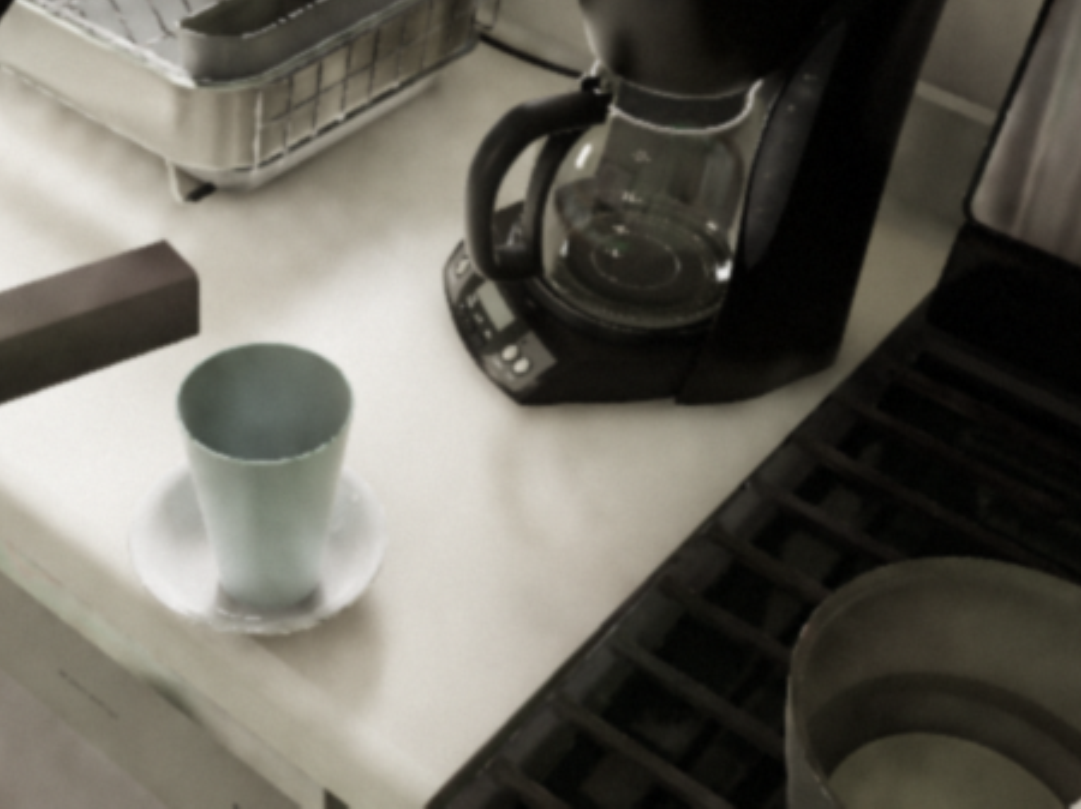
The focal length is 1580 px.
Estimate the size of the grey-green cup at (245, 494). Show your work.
Physical size ≈ 13.8 cm
Opposite edges: (226, 592), (276, 343)
Size in the image = √((276 − 226)² + (592 − 343)²) = 254 px
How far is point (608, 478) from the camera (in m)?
0.948
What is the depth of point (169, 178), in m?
1.143
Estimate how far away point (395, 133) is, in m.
1.210
